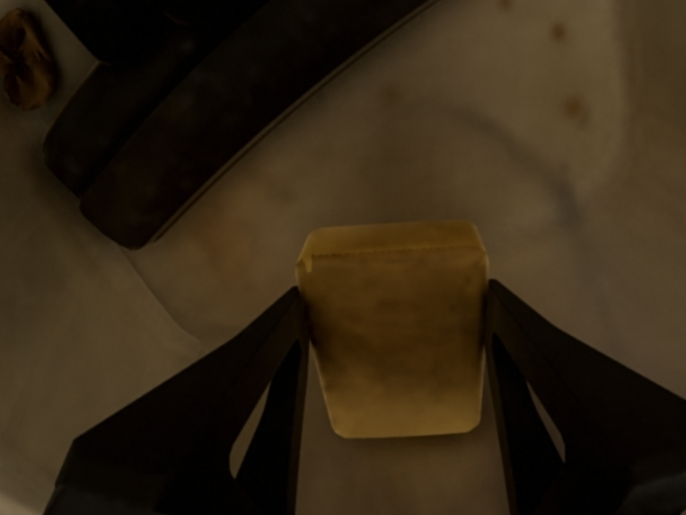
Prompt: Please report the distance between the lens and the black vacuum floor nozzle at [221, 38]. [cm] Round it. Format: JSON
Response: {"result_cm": 13}

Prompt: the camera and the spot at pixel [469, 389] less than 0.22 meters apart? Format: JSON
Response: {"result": true}

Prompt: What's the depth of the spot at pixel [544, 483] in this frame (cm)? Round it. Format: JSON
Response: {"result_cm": 8}

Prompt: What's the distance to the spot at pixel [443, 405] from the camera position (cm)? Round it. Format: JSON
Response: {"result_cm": 12}

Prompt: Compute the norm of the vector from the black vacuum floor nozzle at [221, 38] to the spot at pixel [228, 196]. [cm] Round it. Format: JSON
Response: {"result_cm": 7}

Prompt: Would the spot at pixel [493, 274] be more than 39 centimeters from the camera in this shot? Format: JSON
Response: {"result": false}

